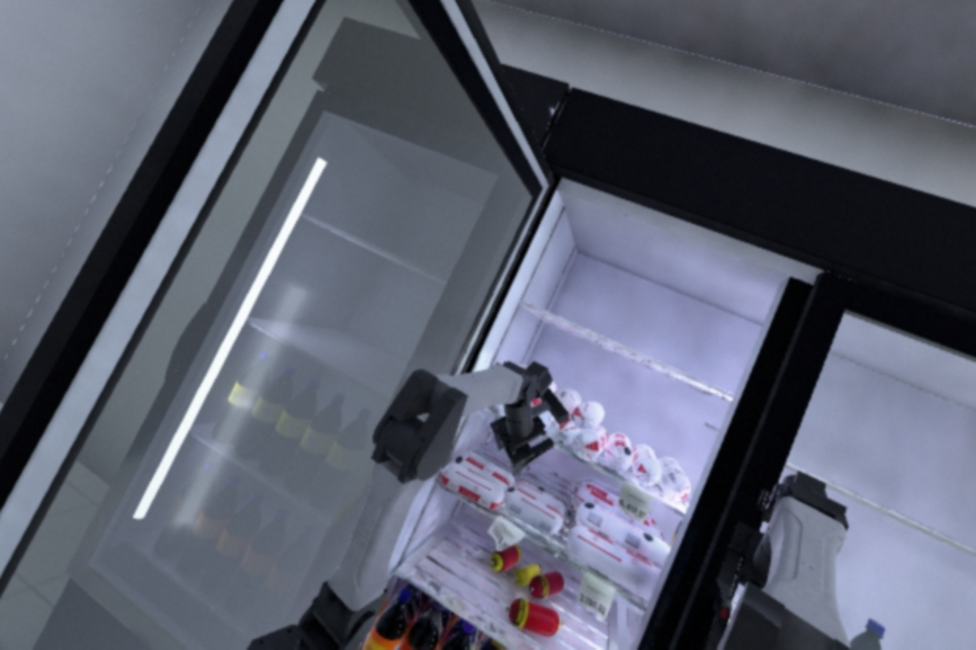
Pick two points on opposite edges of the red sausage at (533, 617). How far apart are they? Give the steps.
Physical span ≈ 16.7 cm
Edge pixels: (506, 608), (562, 627)
Span in pixels = √((562 - 506)² + (627 - 608)²) = 59 px
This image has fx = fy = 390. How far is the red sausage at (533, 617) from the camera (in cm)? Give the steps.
Distance = focal length × physical span / span in pixels = 390 × 16.7 / 59 = 110.4 cm
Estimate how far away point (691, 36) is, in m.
1.647
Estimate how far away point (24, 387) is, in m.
0.328
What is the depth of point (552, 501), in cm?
112.8
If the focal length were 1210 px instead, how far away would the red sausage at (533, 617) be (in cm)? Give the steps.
Distance = focal length × physical span / span in pixels = 1210 × 16.7 / 59 = 342.5 cm
